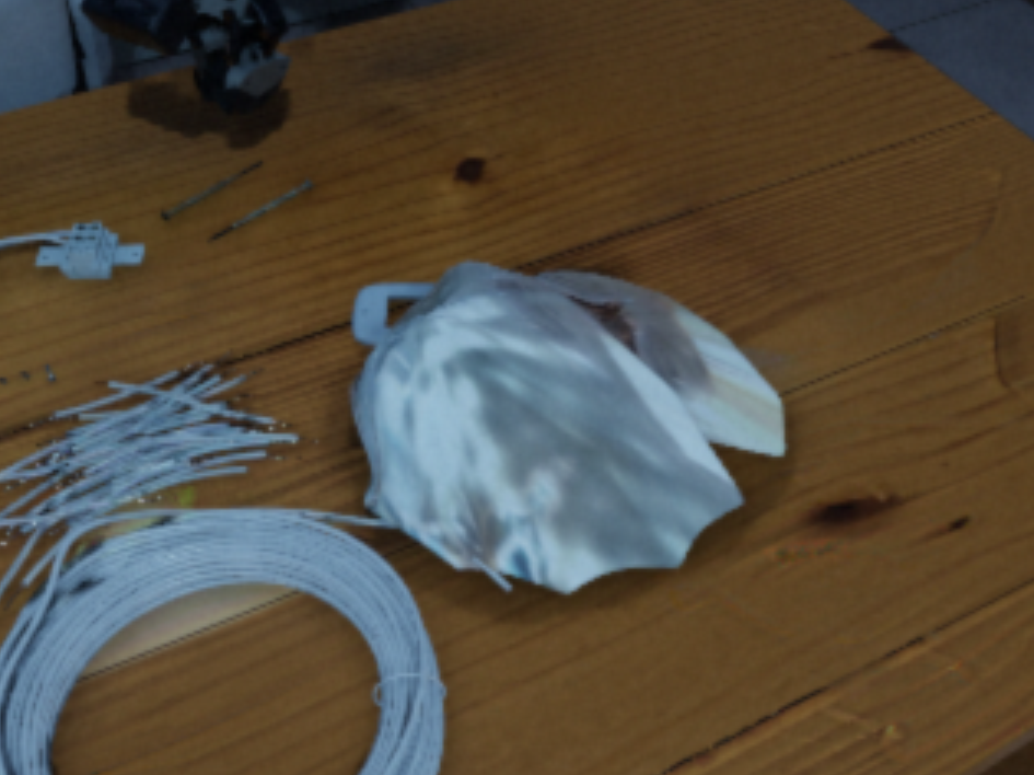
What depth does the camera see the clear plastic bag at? 770 mm.
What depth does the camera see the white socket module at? 905 mm.
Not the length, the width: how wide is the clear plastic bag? 243 mm.
